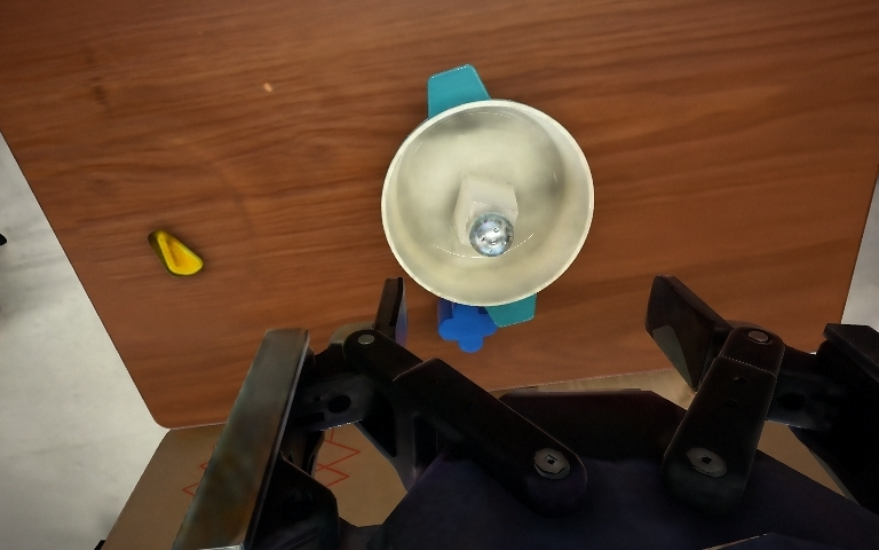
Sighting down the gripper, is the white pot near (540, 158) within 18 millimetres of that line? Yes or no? No
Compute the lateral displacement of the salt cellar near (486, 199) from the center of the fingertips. Left by 4 millimetres
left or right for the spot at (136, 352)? Left
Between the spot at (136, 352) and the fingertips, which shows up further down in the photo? The spot at (136, 352)
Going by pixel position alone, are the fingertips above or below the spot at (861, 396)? Above
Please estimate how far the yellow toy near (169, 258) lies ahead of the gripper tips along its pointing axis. Approximately 149 millimetres
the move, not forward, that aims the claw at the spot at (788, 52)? Right by 188 millimetres, then up by 84 millimetres
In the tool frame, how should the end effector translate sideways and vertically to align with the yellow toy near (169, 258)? Left by 231 millimetres, then down by 53 millimetres
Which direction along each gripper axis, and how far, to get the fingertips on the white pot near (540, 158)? Right by 37 millimetres, then up by 18 millimetres, then forward by 158 millimetres
